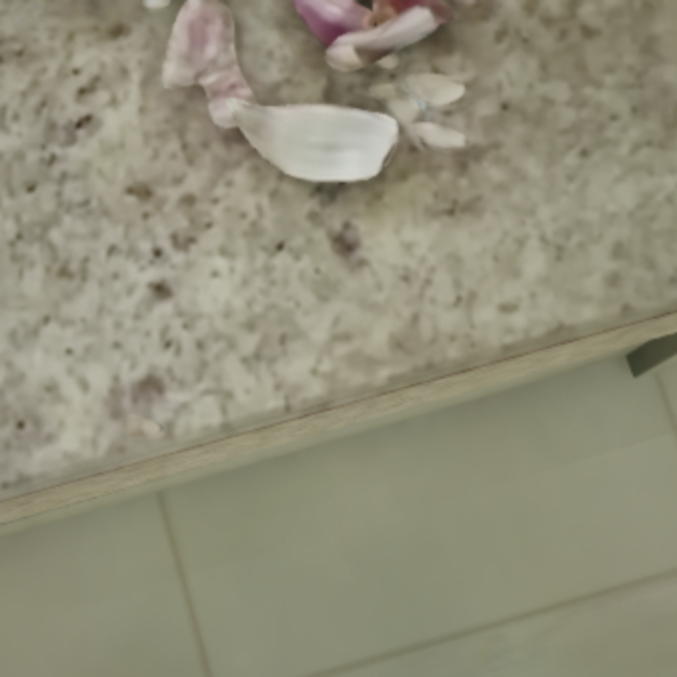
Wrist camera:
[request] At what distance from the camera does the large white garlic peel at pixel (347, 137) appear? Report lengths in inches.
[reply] 10.3 in.
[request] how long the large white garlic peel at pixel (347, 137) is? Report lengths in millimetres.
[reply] 35 mm.
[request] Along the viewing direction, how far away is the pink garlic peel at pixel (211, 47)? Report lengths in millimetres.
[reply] 270 mm.
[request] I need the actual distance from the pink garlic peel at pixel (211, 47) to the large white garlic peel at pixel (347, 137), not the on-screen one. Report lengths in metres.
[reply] 0.040 m.
